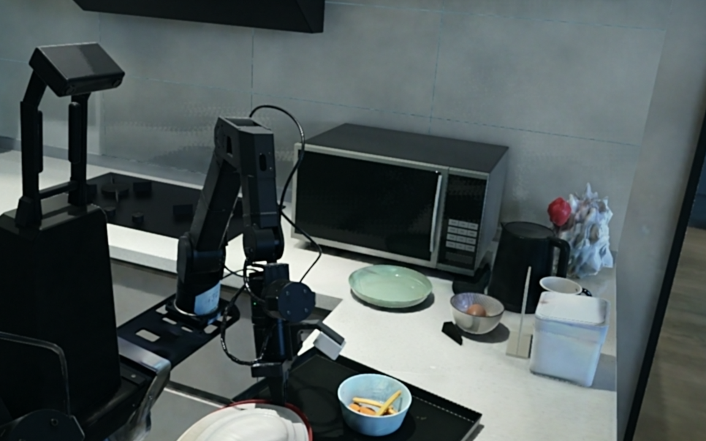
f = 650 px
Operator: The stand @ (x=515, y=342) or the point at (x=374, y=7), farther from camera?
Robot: The point at (x=374, y=7)
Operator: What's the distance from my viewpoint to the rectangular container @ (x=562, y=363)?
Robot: 1.25m
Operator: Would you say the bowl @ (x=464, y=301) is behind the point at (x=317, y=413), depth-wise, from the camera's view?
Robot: Yep
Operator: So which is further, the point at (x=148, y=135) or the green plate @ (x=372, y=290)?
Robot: The point at (x=148, y=135)
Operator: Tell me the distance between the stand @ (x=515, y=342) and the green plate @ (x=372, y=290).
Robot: 0.37m
